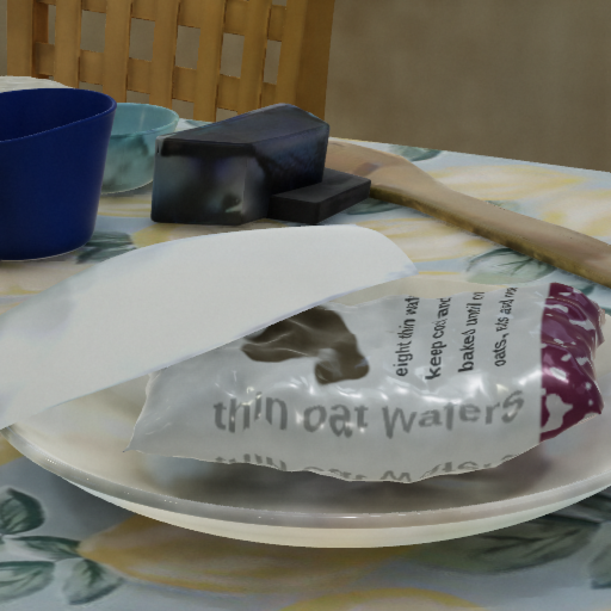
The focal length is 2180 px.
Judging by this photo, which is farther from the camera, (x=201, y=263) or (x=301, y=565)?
(x=201, y=263)

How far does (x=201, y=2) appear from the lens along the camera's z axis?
185.3cm

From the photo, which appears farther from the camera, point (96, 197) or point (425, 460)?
point (96, 197)

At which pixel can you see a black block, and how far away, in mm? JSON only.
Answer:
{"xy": [221, 184], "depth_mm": 946}

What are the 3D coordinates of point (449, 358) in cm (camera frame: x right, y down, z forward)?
(4.3, 1.6, 64.6)

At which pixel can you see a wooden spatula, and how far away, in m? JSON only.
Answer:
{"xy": [520, 236], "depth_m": 0.914}

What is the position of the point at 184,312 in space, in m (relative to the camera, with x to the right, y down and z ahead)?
(-0.037, 0.002, 0.663)

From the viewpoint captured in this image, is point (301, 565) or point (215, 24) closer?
point (301, 565)

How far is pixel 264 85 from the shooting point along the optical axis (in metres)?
1.800

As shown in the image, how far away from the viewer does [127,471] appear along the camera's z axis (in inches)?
26.17

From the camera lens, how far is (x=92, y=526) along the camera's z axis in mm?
640

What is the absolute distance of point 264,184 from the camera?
0.956 metres

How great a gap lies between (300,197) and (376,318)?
11.55 inches

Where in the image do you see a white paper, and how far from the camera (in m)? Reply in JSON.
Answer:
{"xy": [203, 287], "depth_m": 0.676}

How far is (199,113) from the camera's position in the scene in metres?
1.861

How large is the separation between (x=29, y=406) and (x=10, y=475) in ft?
0.183

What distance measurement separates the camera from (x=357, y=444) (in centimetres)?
63.1

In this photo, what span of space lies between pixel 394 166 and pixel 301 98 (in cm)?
73.8

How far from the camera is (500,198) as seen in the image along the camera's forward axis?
1.000 meters

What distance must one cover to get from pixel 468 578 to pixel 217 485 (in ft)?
0.306
